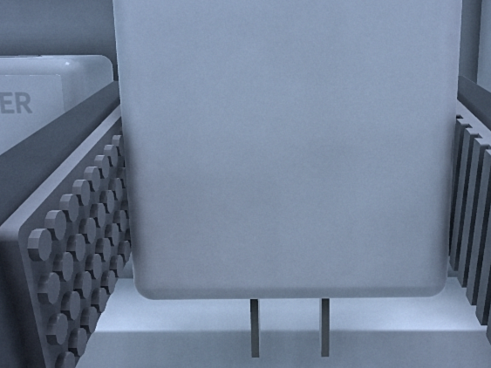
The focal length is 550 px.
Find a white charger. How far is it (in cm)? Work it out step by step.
Location: (269, 95)
Endpoints: (124, 157), (453, 151)
Span in pixels = sqrt((453 - 124)**2 + (157 - 151)**2) = 329 px
Real span ~ 4.8 cm
Depth = focal length * real span / span in pixels = 550 * 4.8 / 329 = 8.0 cm
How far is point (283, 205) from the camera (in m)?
0.082
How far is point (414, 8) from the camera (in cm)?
7.6
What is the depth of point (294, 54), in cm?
7.7
